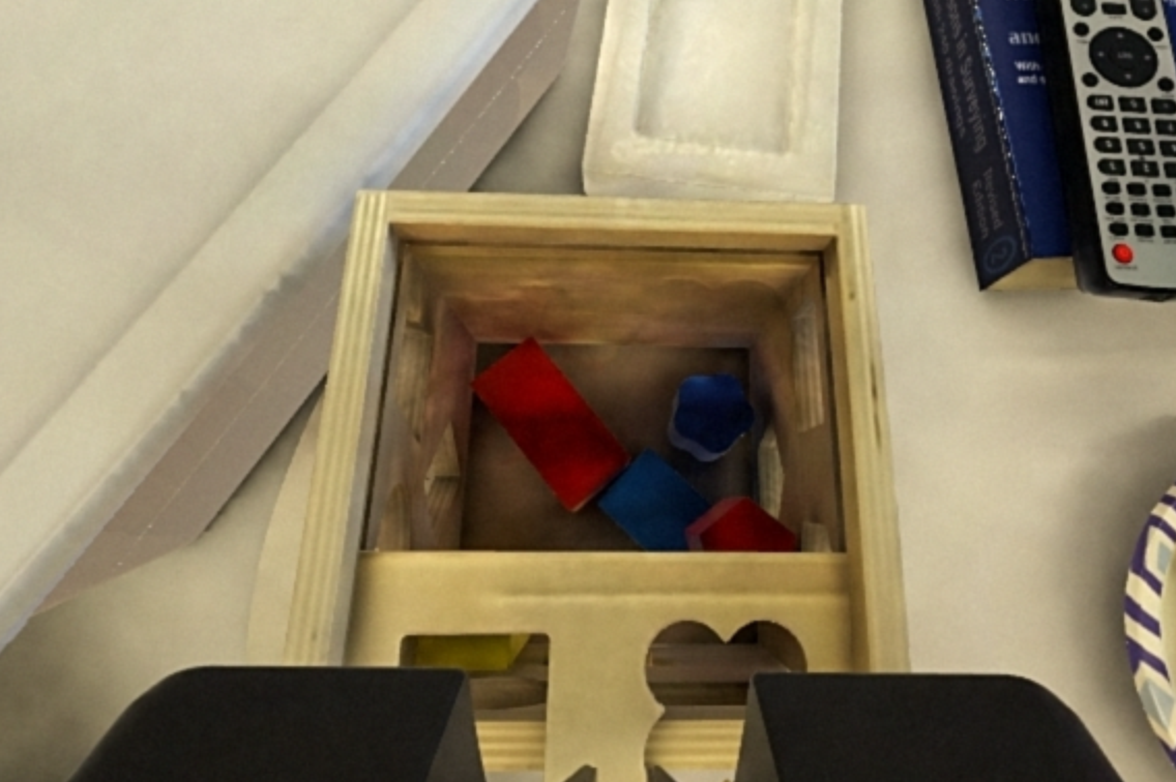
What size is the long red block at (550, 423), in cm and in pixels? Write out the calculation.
Real span ≈ 6.3 cm
Edge pixels: (500, 360), (602, 487)
Apparent span = sqrt((602 - 500)^2 + (487 - 360)^2) = 163 px
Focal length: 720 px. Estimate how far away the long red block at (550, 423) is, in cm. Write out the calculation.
Depth = focal length * real span / apparent span = 720 * 6.3 / 163 = 27.8 cm
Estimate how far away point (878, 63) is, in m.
0.381
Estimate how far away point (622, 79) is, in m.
0.338
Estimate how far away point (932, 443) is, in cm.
32.1
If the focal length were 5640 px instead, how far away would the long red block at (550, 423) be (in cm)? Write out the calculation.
Depth = focal length * real span / apparent span = 5640 * 6.3 / 163 = 218.0 cm
